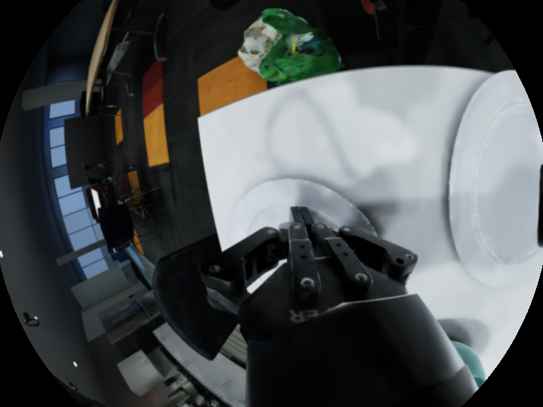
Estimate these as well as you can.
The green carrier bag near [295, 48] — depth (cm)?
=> 54.6 cm.
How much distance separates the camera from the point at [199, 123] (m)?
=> 0.231 m.
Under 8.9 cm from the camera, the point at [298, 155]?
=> No.
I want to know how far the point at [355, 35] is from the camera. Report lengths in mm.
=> 573 mm.
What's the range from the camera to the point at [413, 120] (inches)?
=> 4.2 in.
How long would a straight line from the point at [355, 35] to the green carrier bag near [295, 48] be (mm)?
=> 351 mm.
